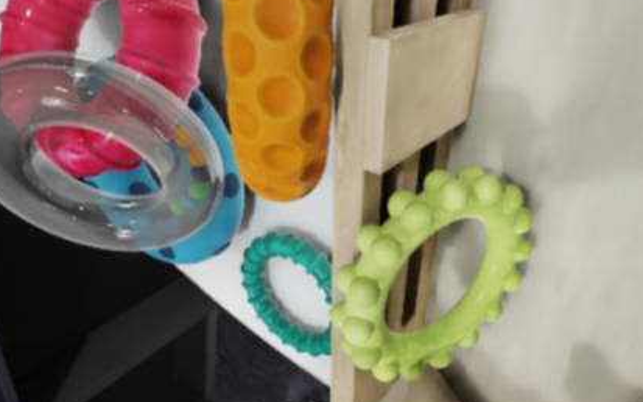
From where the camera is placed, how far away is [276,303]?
0.866 feet

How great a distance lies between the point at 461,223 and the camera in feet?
0.568

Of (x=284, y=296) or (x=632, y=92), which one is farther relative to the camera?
(x=284, y=296)

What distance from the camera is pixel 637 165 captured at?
0.131m

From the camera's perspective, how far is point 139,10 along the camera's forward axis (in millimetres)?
183

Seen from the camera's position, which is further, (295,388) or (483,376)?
(295,388)

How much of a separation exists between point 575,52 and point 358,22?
0.202 feet

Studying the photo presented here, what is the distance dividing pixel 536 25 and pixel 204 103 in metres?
0.135

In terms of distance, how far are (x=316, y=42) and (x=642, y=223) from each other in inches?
3.96

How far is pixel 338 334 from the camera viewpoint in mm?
155

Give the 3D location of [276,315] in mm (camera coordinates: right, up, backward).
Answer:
(-21, -56, -257)

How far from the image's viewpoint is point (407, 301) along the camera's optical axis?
0.187 metres

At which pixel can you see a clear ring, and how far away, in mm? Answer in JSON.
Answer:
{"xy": [75, 209], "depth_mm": 206}

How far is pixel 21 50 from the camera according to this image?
0.720 ft

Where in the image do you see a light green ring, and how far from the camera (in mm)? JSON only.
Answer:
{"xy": [418, 222], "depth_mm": 123}

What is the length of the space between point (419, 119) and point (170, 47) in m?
0.097

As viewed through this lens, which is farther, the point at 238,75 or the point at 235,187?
the point at 235,187

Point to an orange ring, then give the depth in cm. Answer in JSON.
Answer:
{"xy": [274, 44], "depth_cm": 10.5}

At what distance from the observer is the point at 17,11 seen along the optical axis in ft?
0.719

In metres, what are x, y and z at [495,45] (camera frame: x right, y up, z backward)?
(0.049, 0.043, -0.144)

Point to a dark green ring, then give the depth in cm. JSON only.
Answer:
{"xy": [276, 242], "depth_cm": 22.9}
